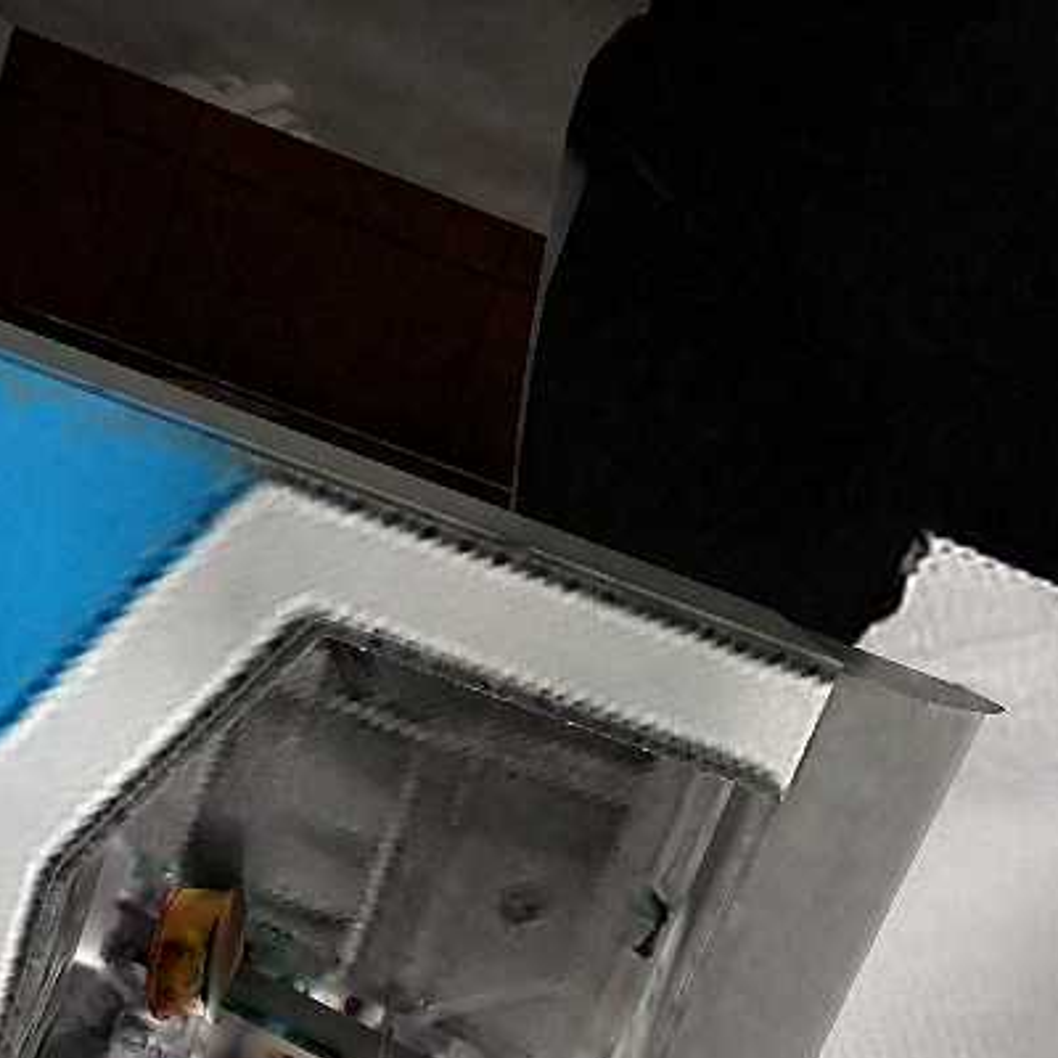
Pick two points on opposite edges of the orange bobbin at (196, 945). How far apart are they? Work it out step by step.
Physical size ≈ 1.8 cm
Opposite edges: (190, 1015), (201, 888)
Size in the image = √((201 - 190)² + (1015 - 888)²) = 127 px
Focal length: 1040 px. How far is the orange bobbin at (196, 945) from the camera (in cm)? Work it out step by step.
Depth = focal length · physical size / size in the image = 1040 · 1.8 / 127 = 14.7 cm
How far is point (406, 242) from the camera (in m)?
0.860
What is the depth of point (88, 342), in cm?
83.8
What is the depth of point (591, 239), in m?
0.243
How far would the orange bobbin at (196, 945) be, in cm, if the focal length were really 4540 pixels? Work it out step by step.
Depth = focal length · physical size / size in the image = 4540 · 1.8 / 127 = 64.3 cm
